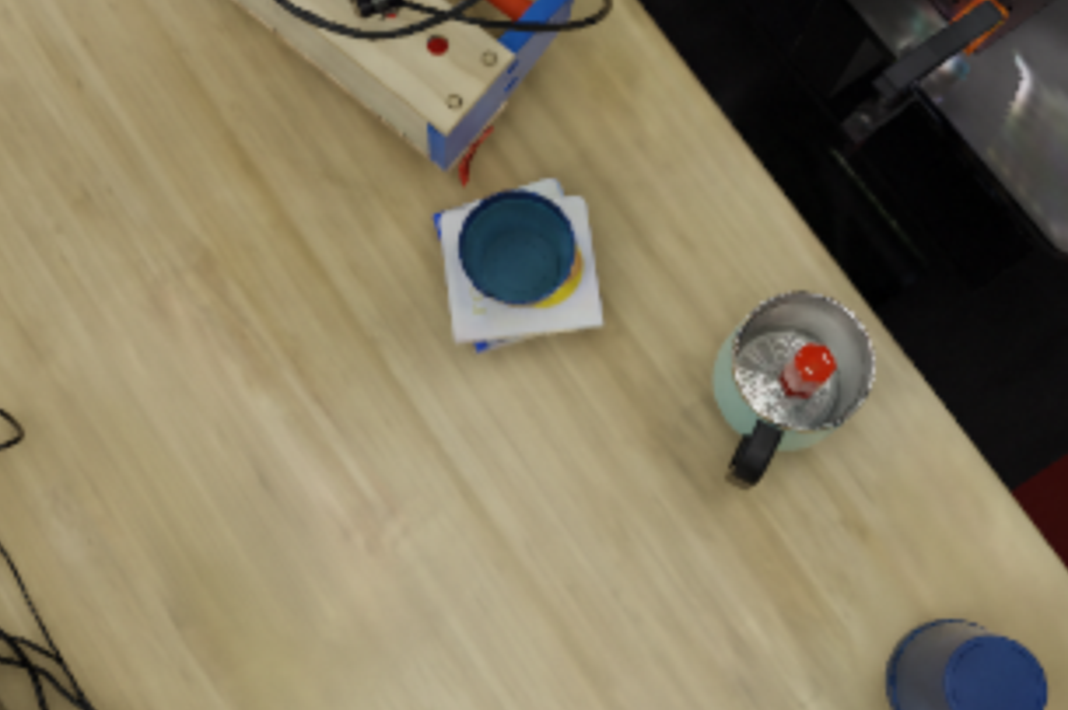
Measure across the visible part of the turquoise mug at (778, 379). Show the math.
Actual size ≈ 9.3 cm
Endpoints: (739, 322), (819, 440)
Size in pixels = √((819 − 739)² + (440 − 322)²) = 143 px
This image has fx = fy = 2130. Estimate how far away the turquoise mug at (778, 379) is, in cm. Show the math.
Distance = focal length × actual size / size in pixels = 2130 × 9.3 / 143 = 138.5 cm
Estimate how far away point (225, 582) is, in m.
1.439
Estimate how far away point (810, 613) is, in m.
1.393
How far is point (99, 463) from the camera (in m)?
1.471
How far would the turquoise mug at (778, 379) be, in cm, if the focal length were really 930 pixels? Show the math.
Distance = focal length × actual size / size in pixels = 930 × 9.3 / 143 = 60.5 cm
